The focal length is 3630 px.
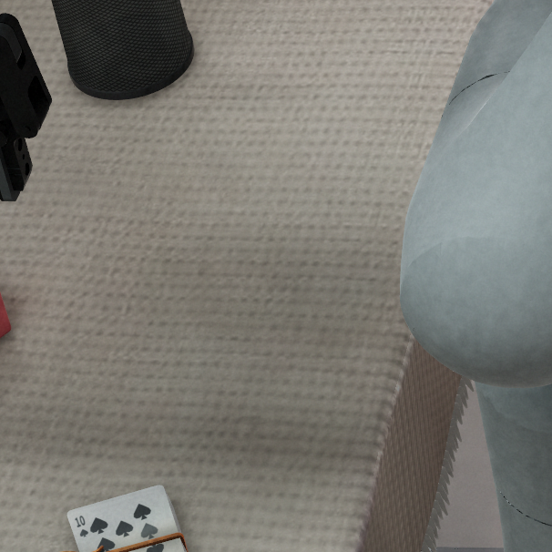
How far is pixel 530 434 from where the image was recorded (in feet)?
5.795

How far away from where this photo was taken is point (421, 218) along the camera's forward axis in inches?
64.73

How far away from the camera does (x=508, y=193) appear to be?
1614 mm

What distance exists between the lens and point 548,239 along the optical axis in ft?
5.275

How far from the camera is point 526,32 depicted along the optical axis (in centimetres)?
170.4

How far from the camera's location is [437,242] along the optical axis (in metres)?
1.621

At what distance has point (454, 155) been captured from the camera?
1.645m
